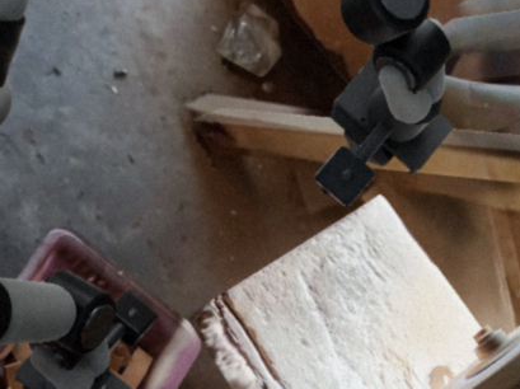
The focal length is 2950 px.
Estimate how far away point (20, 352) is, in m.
3.131
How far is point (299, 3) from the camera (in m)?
3.417
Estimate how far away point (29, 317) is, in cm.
263.2
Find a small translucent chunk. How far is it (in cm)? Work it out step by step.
Position in the image: (248, 51)
Edge pixels: (233, 28), (280, 54)
Size in pixels = sqrt((280 - 233)**2 + (54 - 28)**2) = 54 px
Real size ~ 6.7 cm
Depth = focal length * real size / size in pixels = 2950 * 6.7 / 54 = 366.0 cm
